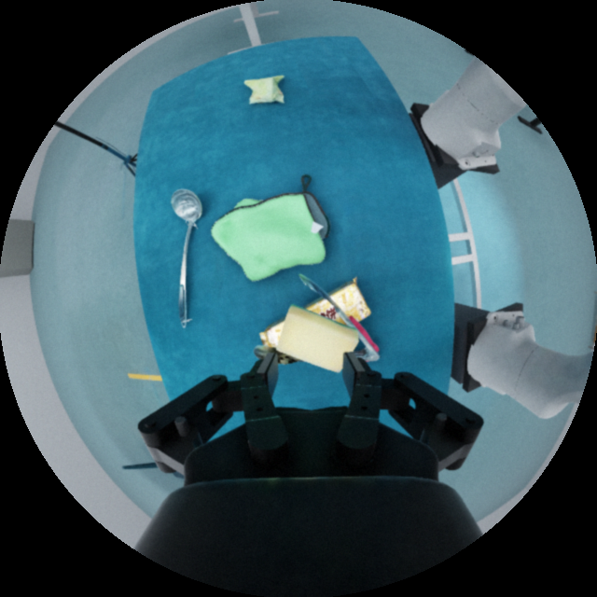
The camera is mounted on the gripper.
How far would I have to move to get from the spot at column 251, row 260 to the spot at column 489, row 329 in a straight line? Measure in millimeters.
482 millimeters

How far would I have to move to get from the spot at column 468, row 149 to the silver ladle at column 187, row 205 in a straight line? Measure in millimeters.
567 millimeters

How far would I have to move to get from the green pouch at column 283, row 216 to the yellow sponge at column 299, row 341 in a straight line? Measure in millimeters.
197 millimeters

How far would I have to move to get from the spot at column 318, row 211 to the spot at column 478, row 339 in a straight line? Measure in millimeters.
410 millimeters

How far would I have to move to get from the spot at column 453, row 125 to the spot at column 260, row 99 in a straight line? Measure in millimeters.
391 millimeters

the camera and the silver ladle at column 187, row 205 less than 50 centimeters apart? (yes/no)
yes

